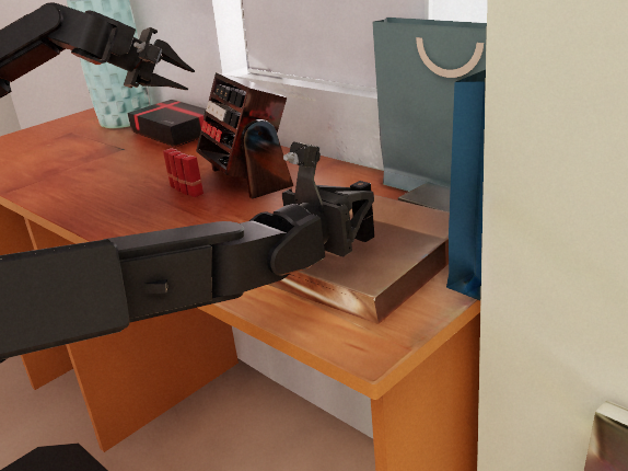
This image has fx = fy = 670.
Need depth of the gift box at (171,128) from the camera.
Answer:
Roughly 1.51 metres.
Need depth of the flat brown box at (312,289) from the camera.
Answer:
Roughly 0.89 metres.
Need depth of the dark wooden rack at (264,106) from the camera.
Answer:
Roughly 1.19 metres.
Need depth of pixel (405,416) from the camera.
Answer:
Roughly 0.84 metres.
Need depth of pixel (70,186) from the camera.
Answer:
Roughly 1.38 metres.
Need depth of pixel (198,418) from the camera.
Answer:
Roughly 1.81 metres.
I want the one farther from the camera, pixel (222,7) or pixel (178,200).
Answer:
Pixel (222,7) is the farther one.
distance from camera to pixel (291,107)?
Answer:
Looks like 1.41 metres.
